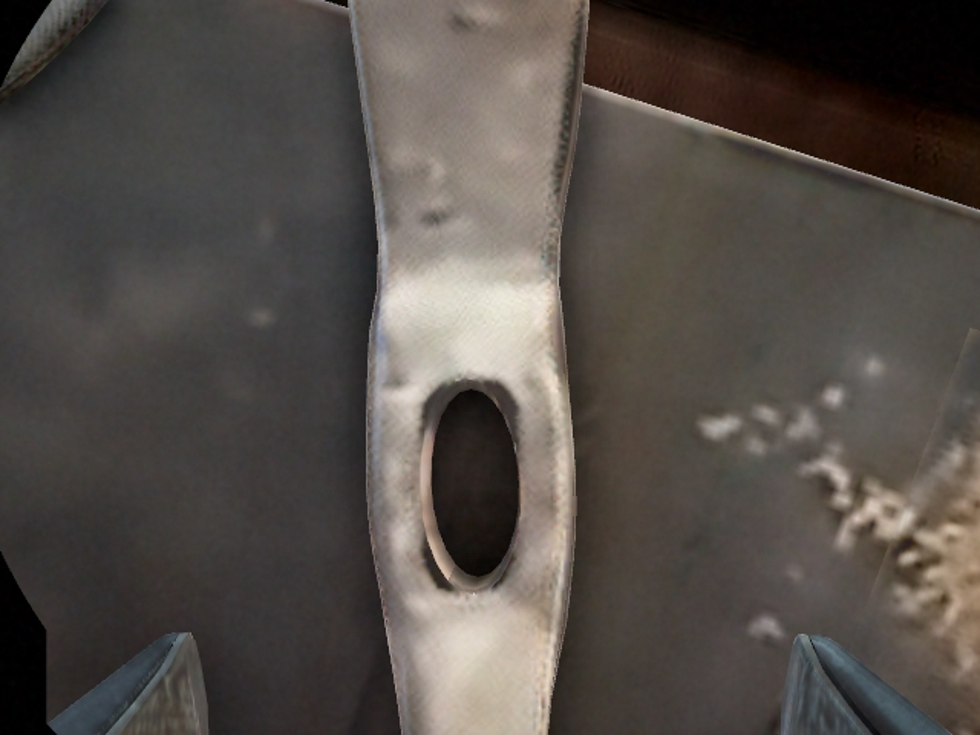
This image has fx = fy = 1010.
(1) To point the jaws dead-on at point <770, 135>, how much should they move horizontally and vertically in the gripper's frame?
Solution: 11.2 centimeters right, 2.1 centimeters down
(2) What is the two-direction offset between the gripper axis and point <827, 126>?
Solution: 13.4 centimeters right, 1.7 centimeters down
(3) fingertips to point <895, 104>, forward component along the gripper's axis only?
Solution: Roughly 32.1 centimeters
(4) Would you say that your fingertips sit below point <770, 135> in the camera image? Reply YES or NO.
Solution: YES
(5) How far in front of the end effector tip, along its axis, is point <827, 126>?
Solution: Roughly 31.7 centimeters
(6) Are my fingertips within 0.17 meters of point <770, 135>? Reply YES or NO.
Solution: NO
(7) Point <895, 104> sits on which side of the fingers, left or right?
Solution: Right
